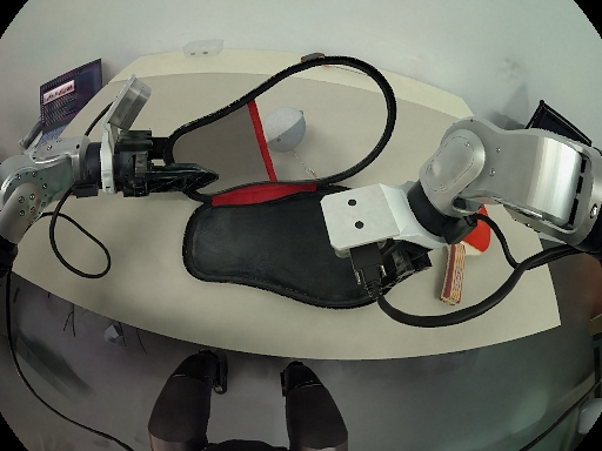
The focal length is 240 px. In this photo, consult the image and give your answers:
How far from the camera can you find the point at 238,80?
513 mm

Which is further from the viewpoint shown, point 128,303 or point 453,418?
point 453,418

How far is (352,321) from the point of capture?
0.267m

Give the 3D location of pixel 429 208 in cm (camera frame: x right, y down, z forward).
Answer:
(9.5, -1.3, 16.3)

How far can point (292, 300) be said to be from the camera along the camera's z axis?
0.273 m

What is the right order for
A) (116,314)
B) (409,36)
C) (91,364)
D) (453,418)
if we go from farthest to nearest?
(453,418) → (91,364) → (409,36) → (116,314)

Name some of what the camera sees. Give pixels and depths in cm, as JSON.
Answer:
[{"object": "clear plastic box", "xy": [212, 44], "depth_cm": 56.8}]

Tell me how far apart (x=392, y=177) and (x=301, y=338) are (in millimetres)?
296

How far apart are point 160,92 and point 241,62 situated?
24.5 centimetres

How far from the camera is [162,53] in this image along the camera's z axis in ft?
2.030

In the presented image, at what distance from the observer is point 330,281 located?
28.8 centimetres

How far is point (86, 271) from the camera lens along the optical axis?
0.806ft

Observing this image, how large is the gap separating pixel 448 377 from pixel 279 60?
1.467 meters

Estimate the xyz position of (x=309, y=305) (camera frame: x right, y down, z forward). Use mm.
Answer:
(10, 93, 272)

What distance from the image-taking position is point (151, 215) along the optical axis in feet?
0.998

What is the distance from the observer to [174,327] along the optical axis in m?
0.237

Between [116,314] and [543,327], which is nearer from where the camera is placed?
[116,314]

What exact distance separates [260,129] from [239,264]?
0.161m
